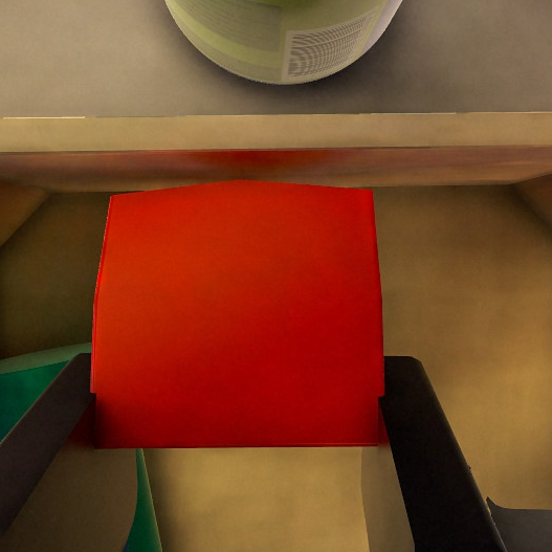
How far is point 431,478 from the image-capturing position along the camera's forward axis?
0.05 meters

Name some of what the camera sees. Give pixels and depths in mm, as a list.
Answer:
- red block [192,317]: 68 mm

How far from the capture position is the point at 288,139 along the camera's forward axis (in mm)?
83

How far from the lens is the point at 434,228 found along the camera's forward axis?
0.14m

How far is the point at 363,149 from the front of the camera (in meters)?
0.08

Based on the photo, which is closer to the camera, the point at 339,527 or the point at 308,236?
the point at 308,236

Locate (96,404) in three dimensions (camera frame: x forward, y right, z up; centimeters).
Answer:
(6.6, -1.7, -1.3)

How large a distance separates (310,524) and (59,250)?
78 mm

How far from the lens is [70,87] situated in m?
0.14

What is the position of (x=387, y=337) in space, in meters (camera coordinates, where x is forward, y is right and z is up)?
(0.143, 0.024, -0.013)

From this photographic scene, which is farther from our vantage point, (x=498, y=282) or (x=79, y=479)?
(x=498, y=282)

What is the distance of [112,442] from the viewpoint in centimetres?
6.5

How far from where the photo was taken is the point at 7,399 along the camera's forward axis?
0.11m

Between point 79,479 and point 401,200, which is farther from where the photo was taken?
point 401,200

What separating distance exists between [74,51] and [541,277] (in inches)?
4.27

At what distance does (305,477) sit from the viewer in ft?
0.47

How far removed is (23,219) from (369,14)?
7.9 centimetres

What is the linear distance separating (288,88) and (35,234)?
0.06 m
